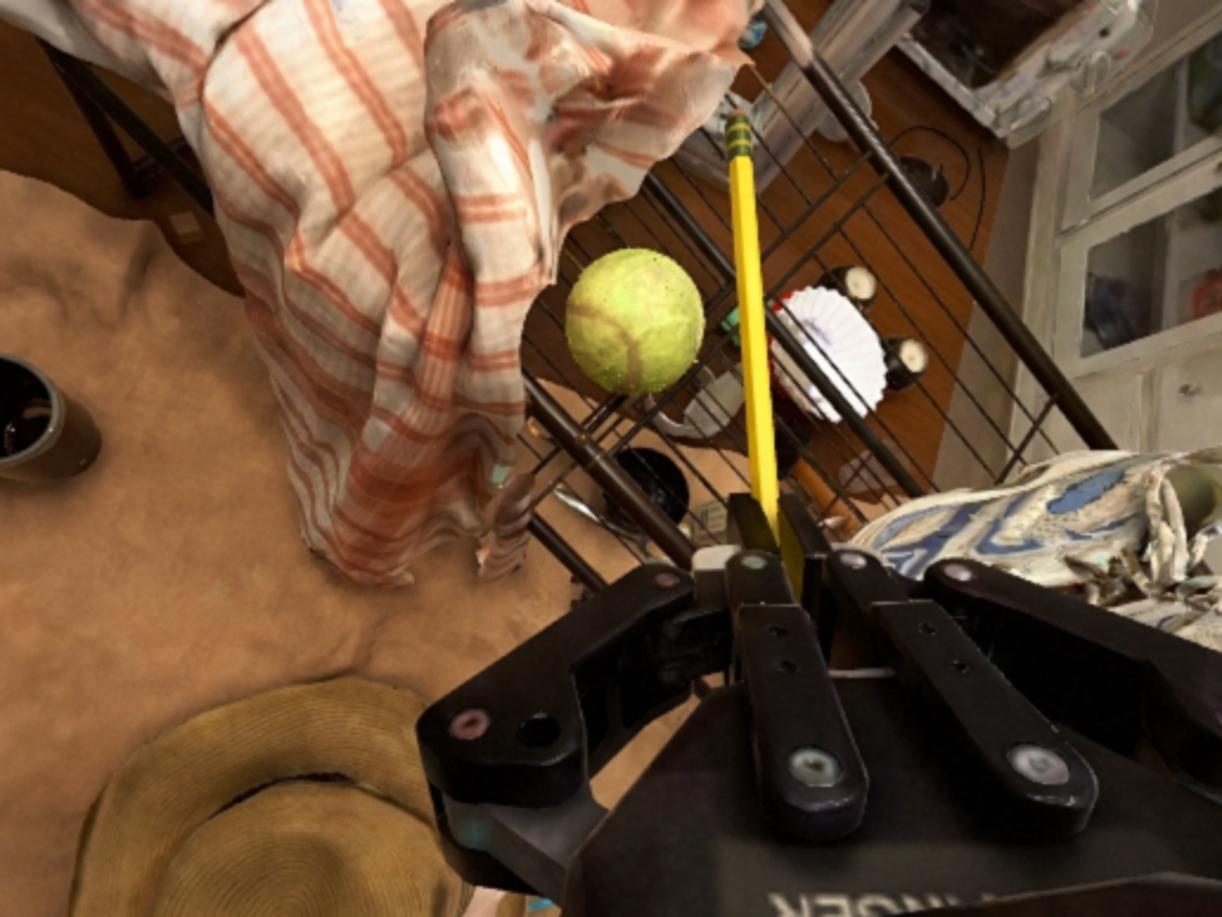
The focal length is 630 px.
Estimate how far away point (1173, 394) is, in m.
1.599
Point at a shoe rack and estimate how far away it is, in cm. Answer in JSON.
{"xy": [799, 50], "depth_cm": 38.3}
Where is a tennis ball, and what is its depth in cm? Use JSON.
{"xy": [614, 311], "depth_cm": 26.1}
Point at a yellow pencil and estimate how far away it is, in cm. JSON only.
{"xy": [744, 247], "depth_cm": 17.6}
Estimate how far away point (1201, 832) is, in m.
0.071
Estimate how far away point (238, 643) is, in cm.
50.5
